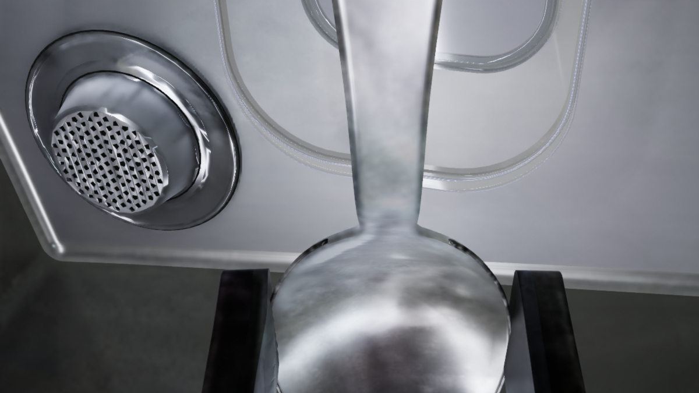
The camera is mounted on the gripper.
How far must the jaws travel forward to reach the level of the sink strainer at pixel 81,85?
23.9 centimeters

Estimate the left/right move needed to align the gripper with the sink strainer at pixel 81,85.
14.0 centimeters to the left

